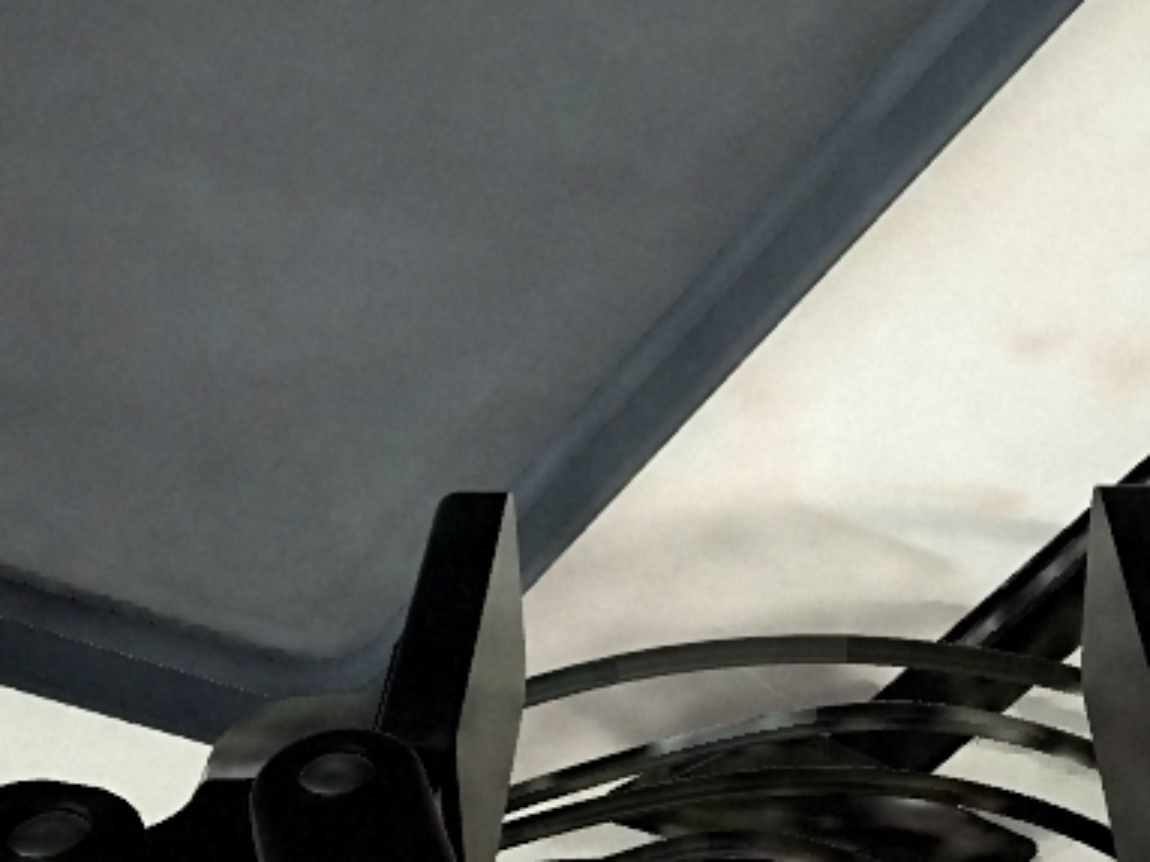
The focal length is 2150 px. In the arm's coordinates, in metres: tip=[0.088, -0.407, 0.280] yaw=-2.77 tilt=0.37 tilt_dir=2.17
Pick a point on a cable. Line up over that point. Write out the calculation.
Cable: pixel (977, 659)
Spot straight below the gripper: above the image
Error right in the image: about 0.059 m
Error up in the image: about -0.262 m
Image right, in the arm's axes = (cos(yaw), sin(yaw)) = (cos(-2.77), sin(-2.77)) = (-0.932, -0.363)
Image up, in the arm's axes = (-sin(yaw), cos(yaw)) = (0.363, -0.932)
Move = error right * image right + error up * image up = 0.059 * (-0.932, -0.363) + (-0.262) * (0.363, -0.932) = (-0.150, 0.223) m
Target = tip + move = (0.088, -0.407) + (-0.150, 0.223) = (-0.062, -0.184) m
Distance to move = sqrt((-0.150)^2 + 0.223^2) = 0.269 m
Already lined up (within 0.02 m)? 0.269 >= 0.02, so no
